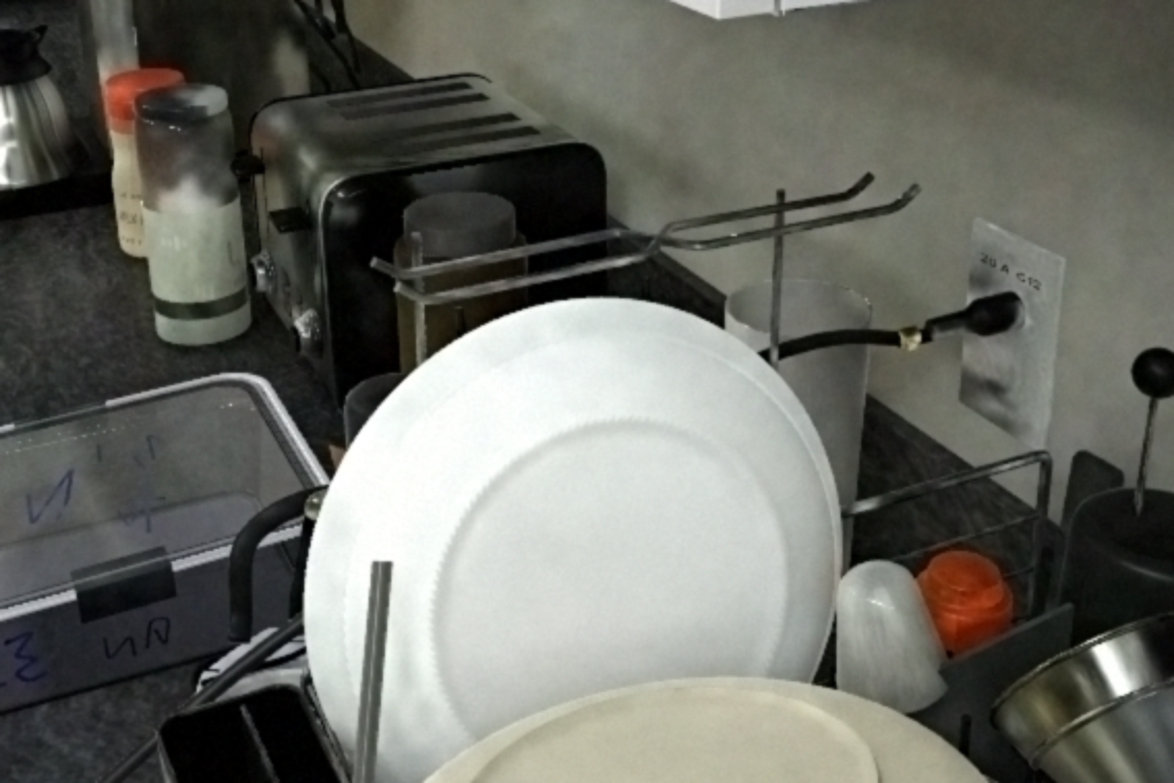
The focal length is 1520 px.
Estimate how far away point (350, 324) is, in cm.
113.5
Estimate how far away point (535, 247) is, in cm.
56.6
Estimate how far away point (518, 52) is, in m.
1.407
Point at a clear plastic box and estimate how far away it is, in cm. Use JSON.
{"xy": [104, 514], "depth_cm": 89.4}
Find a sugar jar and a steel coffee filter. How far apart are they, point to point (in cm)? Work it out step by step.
Sugar jar: pixel (199, 212), depth ≈ 125.0 cm
Steel coffee filter: pixel (1166, 686), depth ≈ 50.7 cm
Gap in the image plane ≈ 51.4 cm
Depth gap = 125.0 - 50.7 = 74.3 cm
Total distance = sqrt(gap in the image plane^2 + depth gap^2) = sqrt(51.4^2 + 74.3^2) = 90.3 cm
